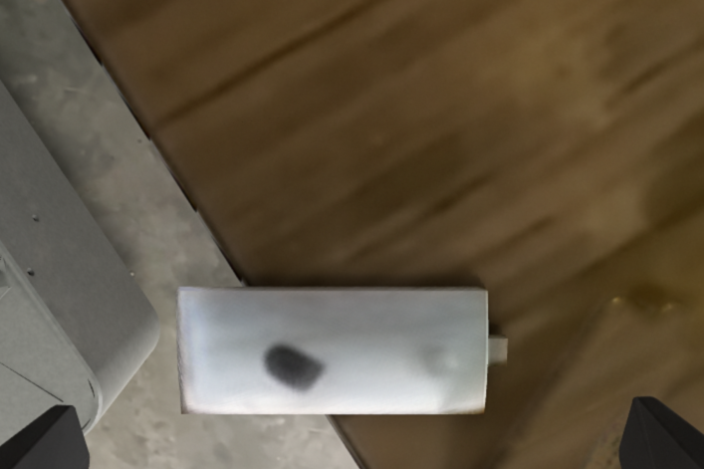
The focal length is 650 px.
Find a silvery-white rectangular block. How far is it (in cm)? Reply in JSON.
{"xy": [351, 333], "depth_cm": 13.0}
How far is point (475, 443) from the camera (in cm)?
14.1
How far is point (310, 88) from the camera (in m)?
0.129
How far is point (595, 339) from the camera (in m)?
0.137
